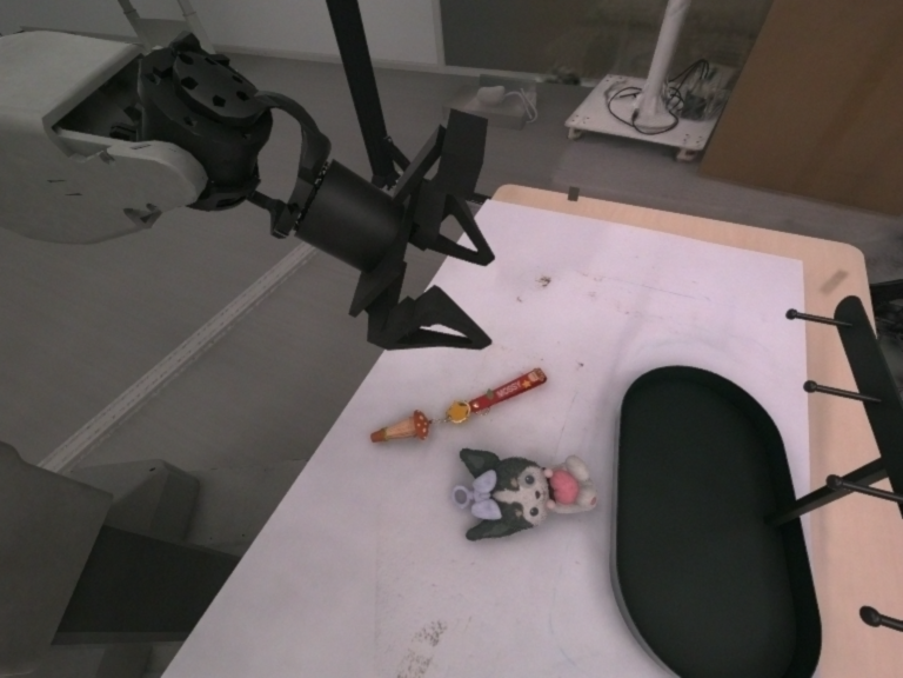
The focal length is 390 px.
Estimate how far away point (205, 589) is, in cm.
61.2
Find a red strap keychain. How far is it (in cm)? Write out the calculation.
Pixel: (532, 379)
Edges: (376, 442), (544, 374)
Apparent span = sqrt((544 - 376)^2 + (442 - 374)^2) = 181 px
True span: about 21.9 cm
Distance from the camera = focal length * true span / apparent span = 390 * 21.9 / 181 = 47.2 cm
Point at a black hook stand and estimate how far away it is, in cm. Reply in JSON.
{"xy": [703, 484], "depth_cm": 39.8}
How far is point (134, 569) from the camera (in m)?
0.495
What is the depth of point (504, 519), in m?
0.367
